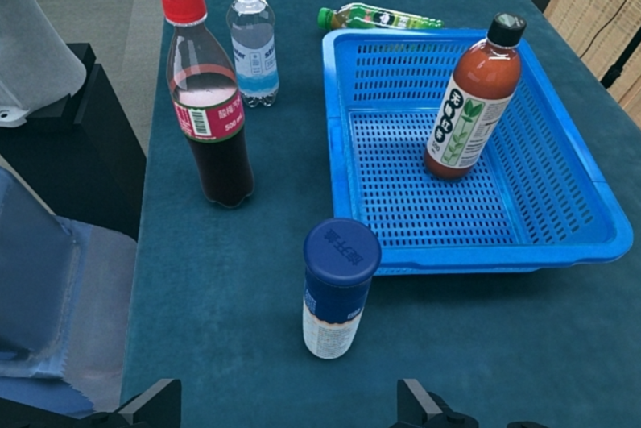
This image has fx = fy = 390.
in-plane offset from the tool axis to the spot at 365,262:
0.041 meters right and 0.055 meters up
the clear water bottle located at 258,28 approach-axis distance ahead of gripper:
0.291 meters
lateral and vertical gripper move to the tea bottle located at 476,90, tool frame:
0.170 meters right and 0.224 meters up
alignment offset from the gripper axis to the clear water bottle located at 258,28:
0.060 meters left and 0.335 meters up
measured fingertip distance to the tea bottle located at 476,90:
0.354 meters
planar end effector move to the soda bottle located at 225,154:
0.083 meters left and 0.163 meters up
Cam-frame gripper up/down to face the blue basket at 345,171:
up
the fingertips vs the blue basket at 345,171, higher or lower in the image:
lower
